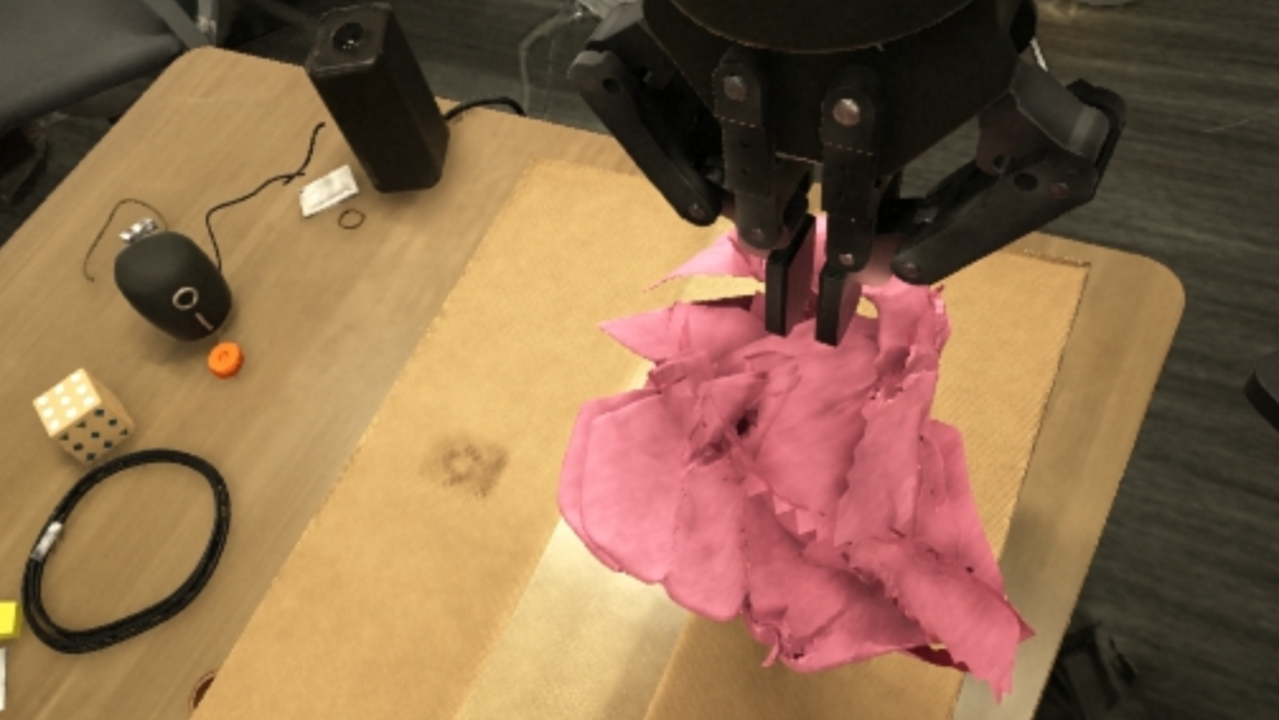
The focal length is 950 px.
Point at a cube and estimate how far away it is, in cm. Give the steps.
Pixel: (67, 408)
Edges: (60, 384), (106, 451)
Size in pixels = √((106 − 60)² + (451 − 384)²) = 81 px
Actual size ≈ 7.8 cm
Depth = focal length × actual size / size in pixels = 950 × 7.8 / 81 = 91.5 cm
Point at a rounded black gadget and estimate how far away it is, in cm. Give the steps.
Pixel: (186, 314)
Edges: (136, 310), (189, 236)
Size in pixels = √((189 − 136)² + (310 − 236)²) = 91 px
Actual size ≈ 9.1 cm
Depth = focal length × actual size / size in pixels = 950 × 9.1 / 91 = 95.0 cm
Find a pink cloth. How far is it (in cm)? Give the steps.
Pixel: (802, 446)
Edges: (582, 544), (963, 444)
Size in pixels = √((963 − 582)² + (544 − 444)²) = 394 px
Actual size ≈ 13.2 cm
Depth = focal length × actual size / size in pixels = 950 × 13.2 / 394 = 31.8 cm
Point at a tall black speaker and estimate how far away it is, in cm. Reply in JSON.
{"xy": [354, 90], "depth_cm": 93.4}
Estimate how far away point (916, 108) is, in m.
0.206
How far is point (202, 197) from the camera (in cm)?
112.9
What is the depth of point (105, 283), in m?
1.094
